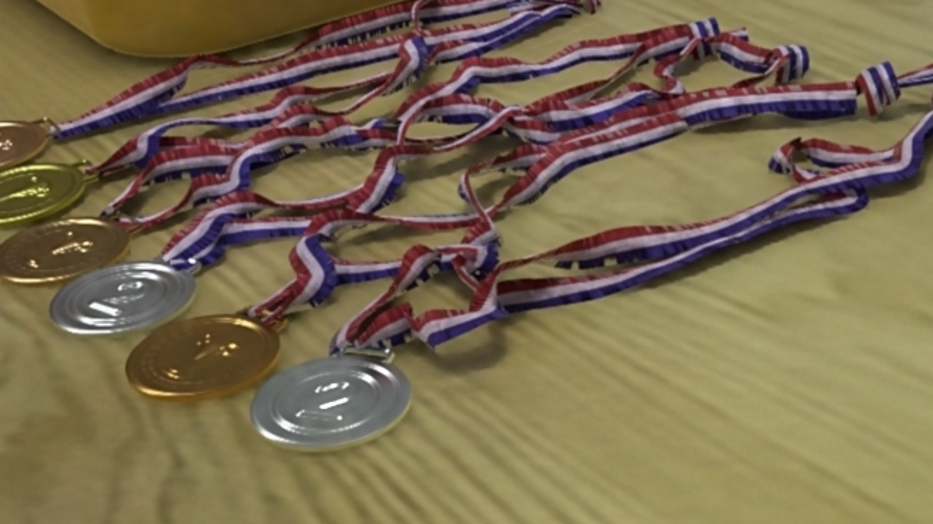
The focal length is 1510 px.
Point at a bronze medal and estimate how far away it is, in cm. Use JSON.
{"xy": [29, 253], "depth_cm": 42.4}
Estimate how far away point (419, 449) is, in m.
0.341
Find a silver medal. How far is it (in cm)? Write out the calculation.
Position in the image: (304, 405)
Edge pixels: (257, 432), (404, 374)
Apparent span = √((404 − 257)² + (432 − 374)²) = 158 px
True span ≈ 3.8 cm
Distance from the camera = focal length × true span / apparent span = 1510 × 3.8 / 158 = 36.3 cm
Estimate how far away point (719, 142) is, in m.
0.475
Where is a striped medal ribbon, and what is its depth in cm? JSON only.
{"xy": [154, 95], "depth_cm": 50.6}
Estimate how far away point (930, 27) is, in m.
0.554
